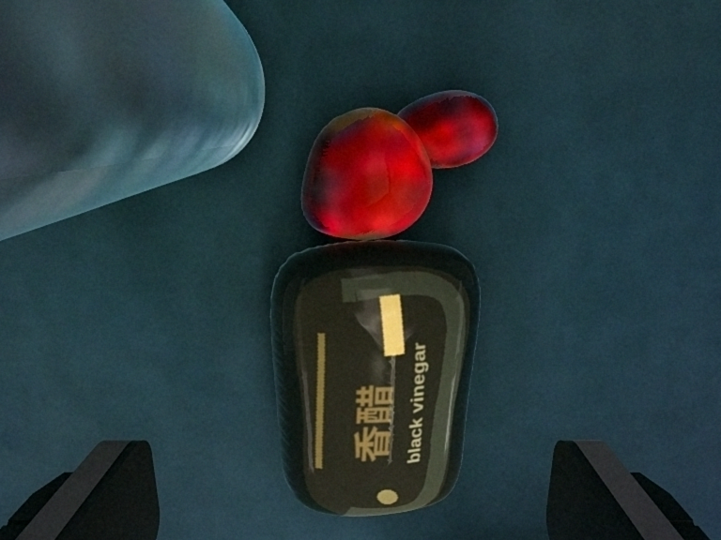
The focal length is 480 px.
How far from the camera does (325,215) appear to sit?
0.111m

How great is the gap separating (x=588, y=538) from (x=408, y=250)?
0.067 metres

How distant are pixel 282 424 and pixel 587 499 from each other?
0.079 meters

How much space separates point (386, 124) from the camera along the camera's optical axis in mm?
105

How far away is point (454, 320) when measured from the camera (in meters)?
0.117

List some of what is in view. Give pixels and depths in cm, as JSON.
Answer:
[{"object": "black container", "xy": [405, 355], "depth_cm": 11.5}]

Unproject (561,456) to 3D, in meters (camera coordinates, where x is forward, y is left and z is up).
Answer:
(0.083, -0.035, -0.032)

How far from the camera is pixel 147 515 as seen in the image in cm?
8.5

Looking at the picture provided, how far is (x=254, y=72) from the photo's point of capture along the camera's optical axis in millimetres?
109

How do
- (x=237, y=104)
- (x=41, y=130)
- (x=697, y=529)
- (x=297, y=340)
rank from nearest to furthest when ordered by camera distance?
(x=41, y=130) < (x=697, y=529) < (x=237, y=104) < (x=297, y=340)

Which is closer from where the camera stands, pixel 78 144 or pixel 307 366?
pixel 78 144

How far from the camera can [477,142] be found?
0.110 m

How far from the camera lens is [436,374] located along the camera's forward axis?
0.387ft

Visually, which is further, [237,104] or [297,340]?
[297,340]

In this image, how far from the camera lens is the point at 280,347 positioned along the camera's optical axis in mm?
121

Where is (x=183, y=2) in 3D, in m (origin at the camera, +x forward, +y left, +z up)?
(0.061, 0.022, 0.034)

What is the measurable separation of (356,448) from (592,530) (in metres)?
0.061

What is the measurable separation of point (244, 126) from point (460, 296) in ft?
0.210
